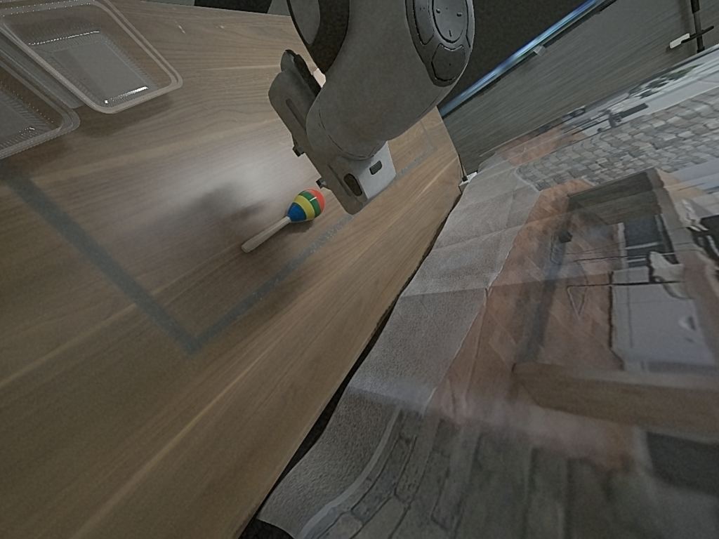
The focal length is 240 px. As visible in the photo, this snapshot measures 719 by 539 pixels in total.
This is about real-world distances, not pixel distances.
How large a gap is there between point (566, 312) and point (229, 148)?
0.583 metres

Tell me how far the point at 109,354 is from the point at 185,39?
520 mm

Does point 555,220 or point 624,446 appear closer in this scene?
point 624,446

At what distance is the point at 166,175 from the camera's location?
1.194ft

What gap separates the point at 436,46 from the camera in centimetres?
15.8

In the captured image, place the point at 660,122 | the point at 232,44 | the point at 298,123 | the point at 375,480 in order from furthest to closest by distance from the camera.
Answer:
the point at 660,122
the point at 232,44
the point at 298,123
the point at 375,480

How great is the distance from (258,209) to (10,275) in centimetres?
29.2

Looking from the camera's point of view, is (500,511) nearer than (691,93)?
Yes

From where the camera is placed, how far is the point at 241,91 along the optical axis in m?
0.470

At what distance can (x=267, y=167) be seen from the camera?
477 millimetres

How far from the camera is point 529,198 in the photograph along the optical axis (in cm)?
62.5

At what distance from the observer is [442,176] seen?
0.987 m

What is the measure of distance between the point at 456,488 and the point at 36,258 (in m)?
0.510

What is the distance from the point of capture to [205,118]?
416 mm

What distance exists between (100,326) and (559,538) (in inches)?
19.37

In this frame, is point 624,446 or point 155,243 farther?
point 155,243

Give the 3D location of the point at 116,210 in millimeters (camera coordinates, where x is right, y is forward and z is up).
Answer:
(-325, 320, 78)

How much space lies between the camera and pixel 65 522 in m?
0.251

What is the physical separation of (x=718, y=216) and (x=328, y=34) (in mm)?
496

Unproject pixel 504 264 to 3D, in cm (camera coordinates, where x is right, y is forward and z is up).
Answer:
(27.7, 45.9, 1.0)

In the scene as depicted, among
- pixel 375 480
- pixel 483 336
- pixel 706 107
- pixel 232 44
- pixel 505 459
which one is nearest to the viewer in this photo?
pixel 505 459

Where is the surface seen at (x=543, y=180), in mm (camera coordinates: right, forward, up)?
(503, 655, 244)

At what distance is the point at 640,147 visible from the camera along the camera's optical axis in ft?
1.741
